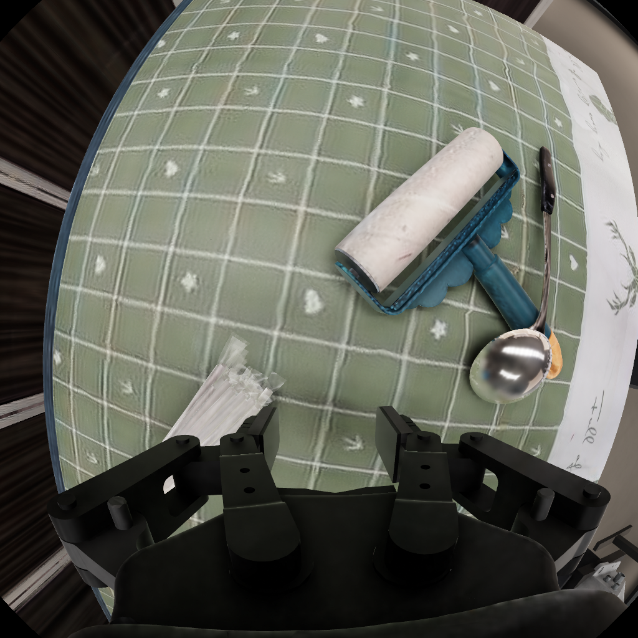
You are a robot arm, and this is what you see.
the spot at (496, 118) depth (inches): 8.3
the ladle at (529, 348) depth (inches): 6.6
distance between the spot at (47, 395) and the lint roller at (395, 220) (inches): 15.0
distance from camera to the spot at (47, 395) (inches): 8.5
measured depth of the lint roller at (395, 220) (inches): 6.6
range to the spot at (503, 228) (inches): 8.3
